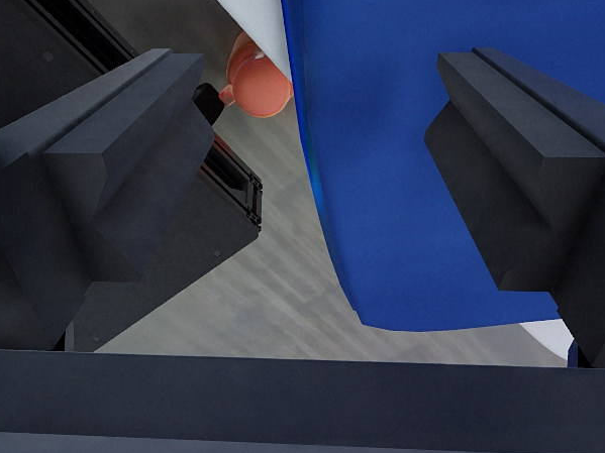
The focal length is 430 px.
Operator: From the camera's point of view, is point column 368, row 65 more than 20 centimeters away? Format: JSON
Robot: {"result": false}
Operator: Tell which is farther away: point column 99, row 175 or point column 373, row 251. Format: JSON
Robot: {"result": "point column 373, row 251"}
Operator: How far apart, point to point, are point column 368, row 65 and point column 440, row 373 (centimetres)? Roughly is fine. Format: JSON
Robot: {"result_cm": 11}
